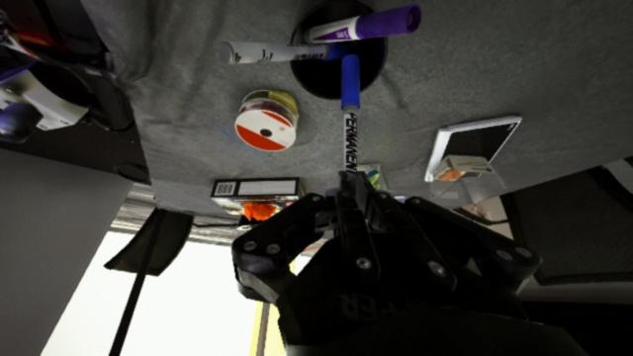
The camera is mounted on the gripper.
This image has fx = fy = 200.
The gripper should point straight at the olive ribbon spool @ 290,100. How far must it move in each in-plane direction? I need it in centimeters.
Go 7.1 cm left and 4.9 cm up.
Right or left: which way to slide the gripper toward the clear box @ 466,176?
Should be right.
how far ahead of the gripper tips is the clear box @ 466,176 along its axis
I need it in centimeters.
19.4 cm from the fingertips.
